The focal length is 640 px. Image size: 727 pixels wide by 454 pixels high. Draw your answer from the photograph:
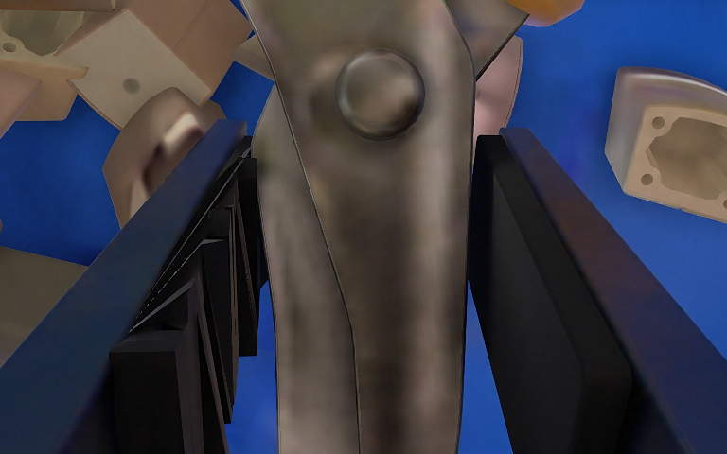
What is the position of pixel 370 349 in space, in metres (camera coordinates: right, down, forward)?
(0.001, 0.013, 0.069)

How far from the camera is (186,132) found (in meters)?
0.173

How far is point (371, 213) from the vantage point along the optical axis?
0.070 meters

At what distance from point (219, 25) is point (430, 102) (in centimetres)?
13.9

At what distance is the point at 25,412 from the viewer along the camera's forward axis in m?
0.036

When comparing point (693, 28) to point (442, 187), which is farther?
point (693, 28)

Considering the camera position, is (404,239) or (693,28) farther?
(693,28)

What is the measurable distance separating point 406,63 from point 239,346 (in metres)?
0.036

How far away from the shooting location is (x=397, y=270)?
69 millimetres

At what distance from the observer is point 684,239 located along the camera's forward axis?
201mm

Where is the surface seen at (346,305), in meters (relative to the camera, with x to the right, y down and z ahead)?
(-0.002, 0.008, 0.069)

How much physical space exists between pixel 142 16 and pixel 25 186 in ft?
0.259

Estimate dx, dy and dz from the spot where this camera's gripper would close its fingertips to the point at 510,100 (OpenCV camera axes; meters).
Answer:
(0.041, -0.032, 0.097)

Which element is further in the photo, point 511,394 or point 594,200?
point 594,200

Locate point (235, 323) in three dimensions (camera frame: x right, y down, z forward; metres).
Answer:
(-0.013, 0.010, 0.066)

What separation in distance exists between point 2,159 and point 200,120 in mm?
81

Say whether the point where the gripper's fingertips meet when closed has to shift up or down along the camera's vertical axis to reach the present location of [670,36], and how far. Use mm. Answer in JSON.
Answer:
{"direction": "up", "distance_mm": 55}

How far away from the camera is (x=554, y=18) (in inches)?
2.82

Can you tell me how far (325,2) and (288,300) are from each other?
0.033 m

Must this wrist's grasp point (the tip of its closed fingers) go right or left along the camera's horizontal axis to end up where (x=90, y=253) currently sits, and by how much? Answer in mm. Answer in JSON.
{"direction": "left", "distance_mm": 91}

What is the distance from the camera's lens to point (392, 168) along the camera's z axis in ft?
0.229

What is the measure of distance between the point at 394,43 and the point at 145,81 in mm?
131

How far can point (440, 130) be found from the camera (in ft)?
0.230

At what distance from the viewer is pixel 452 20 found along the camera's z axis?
0.071 m

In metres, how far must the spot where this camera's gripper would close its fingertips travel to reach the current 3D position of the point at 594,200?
0.136
